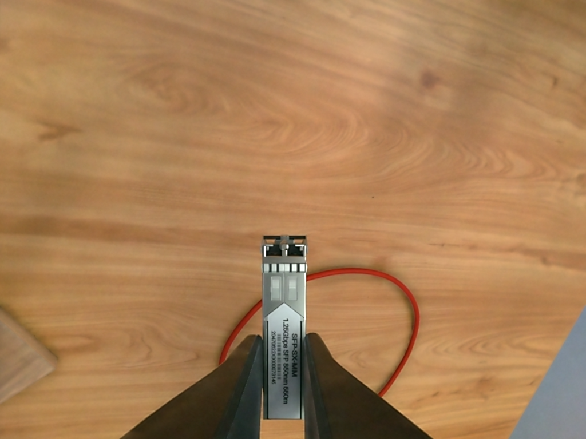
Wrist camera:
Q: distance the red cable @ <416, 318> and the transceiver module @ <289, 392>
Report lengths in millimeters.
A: 359
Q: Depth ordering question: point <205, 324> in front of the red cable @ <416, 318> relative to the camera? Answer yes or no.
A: Yes.
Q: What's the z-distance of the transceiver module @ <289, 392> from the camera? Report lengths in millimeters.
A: 154
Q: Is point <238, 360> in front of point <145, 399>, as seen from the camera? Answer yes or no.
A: Yes.
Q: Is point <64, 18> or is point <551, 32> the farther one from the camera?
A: point <551, 32>
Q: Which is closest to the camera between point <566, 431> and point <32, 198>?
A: point <32, 198>
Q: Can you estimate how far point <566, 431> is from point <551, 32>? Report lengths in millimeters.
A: 546
